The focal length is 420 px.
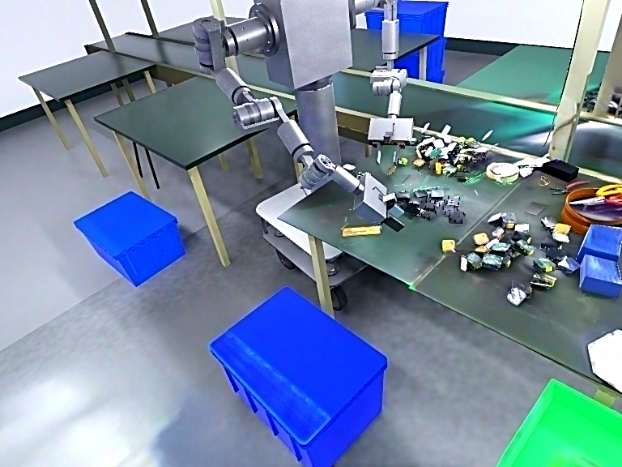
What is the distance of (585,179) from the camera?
4.689 feet

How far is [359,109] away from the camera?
215.9 cm

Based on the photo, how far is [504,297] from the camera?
1089 millimetres

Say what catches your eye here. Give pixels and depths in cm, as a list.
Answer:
- blue plastic bin (317,377): 141.3 cm
- blue box (600,240): 112.0 cm

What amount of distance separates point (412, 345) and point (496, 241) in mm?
803

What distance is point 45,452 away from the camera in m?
1.70

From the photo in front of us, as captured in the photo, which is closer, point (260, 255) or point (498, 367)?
point (498, 367)

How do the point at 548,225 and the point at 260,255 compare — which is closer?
the point at 548,225

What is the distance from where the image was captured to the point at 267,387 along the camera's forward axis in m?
1.41

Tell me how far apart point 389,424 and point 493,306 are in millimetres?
772

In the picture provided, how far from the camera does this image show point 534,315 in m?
1.03

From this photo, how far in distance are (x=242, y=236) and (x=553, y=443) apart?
6.669 ft

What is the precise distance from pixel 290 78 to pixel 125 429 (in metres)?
1.54

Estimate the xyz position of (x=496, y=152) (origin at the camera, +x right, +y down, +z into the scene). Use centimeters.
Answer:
(72.6, -32.0, 164.7)

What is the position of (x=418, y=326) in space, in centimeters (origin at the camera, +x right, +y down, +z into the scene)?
(49.4, 42.6, 192.9)

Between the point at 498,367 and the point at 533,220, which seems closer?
the point at 533,220

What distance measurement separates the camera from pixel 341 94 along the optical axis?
2.36 metres

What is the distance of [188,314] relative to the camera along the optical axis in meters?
2.19
